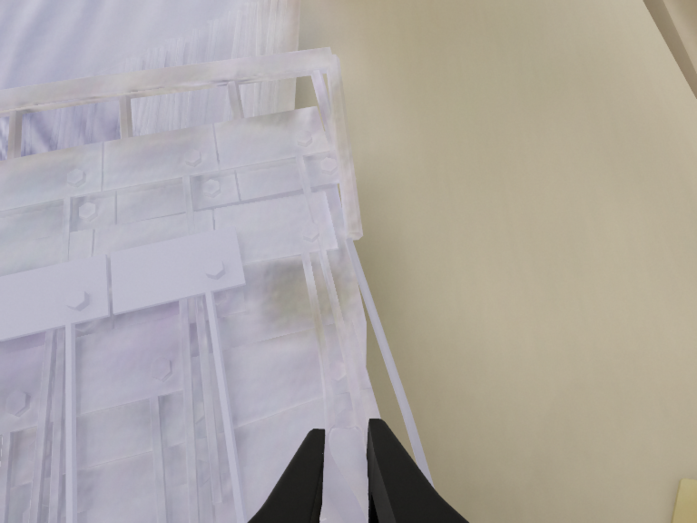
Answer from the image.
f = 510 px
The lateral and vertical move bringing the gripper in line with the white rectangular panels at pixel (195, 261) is 1.7 inches to the left and 0.9 inches up.
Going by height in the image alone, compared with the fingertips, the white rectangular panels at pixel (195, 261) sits higher.
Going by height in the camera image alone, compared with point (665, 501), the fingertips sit higher.
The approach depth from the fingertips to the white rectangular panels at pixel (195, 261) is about 2.1 inches.
